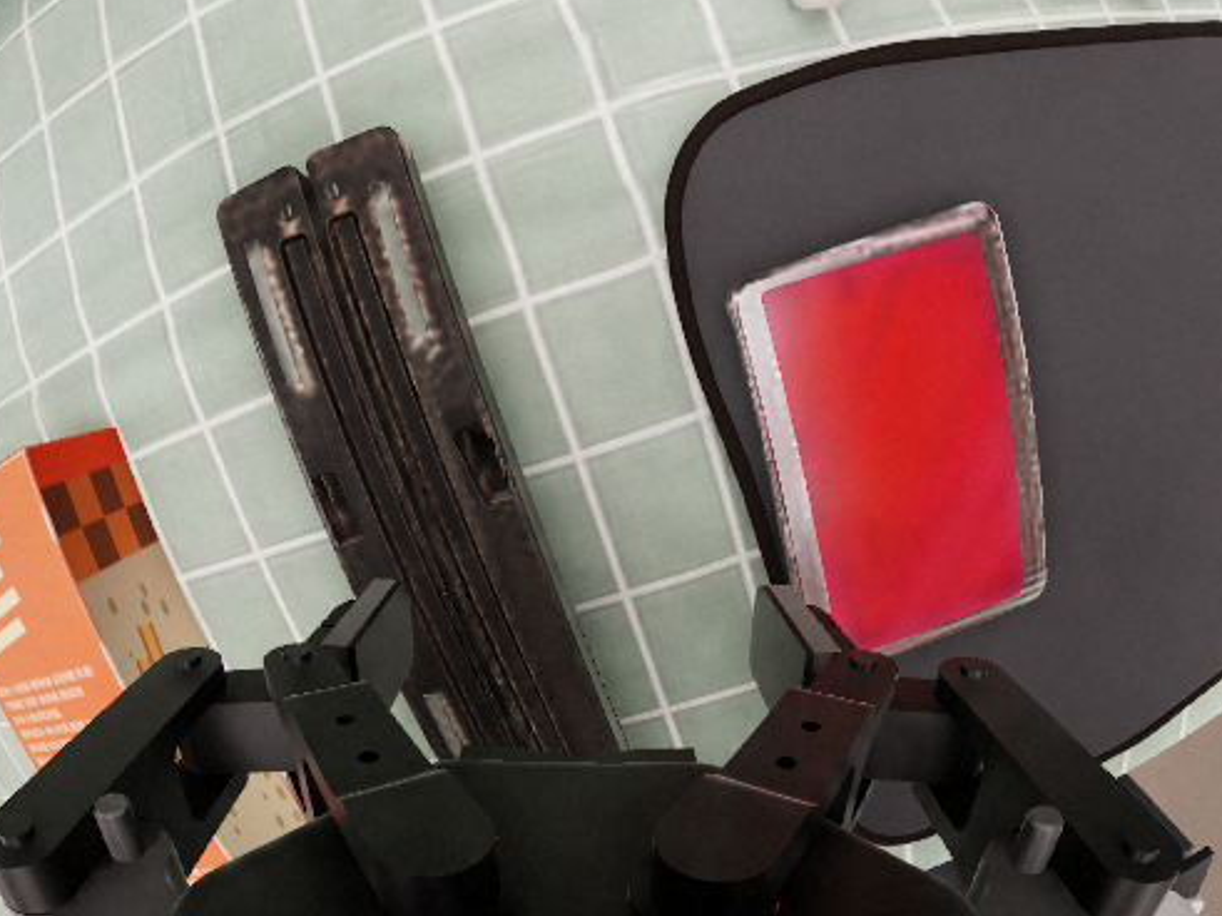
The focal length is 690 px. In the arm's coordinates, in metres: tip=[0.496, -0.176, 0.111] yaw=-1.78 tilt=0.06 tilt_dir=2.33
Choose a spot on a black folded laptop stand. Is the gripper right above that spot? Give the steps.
Black folded laptop stand: at (354, 342)
Where the gripper would land: (590, 535)
Offset right in the picture ≈ -0.067 m
Offset up in the picture ≈ 0.058 m
Picture right, in the arm's axes = (cos(yaw), sin(yaw)) = (cos(-1.78), sin(-1.78)) = (-0.208, -0.978)
Picture up, in the arm's axes = (-sin(yaw), cos(yaw)) = (0.978, -0.208)
Move = offset right × picture right + offset up × picture up = -0.067 × (-0.208, -0.978) + 0.058 × (0.978, -0.208) = (0.071, 0.053) m
New position = tip + move = (0.496, -0.176) + (0.071, 0.053) = (0.567, -0.123) m
Length of the move = √(0.071² + 0.053²) = 0.089 m
Lined up (within 0.02 m)? 0.089 ≥ 0.02, so no
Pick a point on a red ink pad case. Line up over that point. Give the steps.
Red ink pad case: at (909, 349)
Where the gripper would land: (590, 535)
Offset right in the picture ≈ 0.090 m
Offset up in the picture ≈ 0.060 m
Picture right, in the arm's axes = (cos(yaw), sin(yaw)) = (cos(-1.78), sin(-1.78)) = (-0.208, -0.978)
Picture up, in the arm's axes = (-sin(yaw), cos(yaw)) = (0.978, -0.208)
Move = offset right × picture right + offset up × picture up = 0.090 × (-0.208, -0.978) + 0.060 × (0.978, -0.208) = (0.040, -0.101) m
New position = tip + move = (0.496, -0.176) + (0.040, -0.101) = (0.536, -0.277) m
Length of the move = √(0.040² + (-0.101)²) = 0.109 m
Lined up to begin with (within 0.02 m)? 0.109 ≥ 0.02, so no
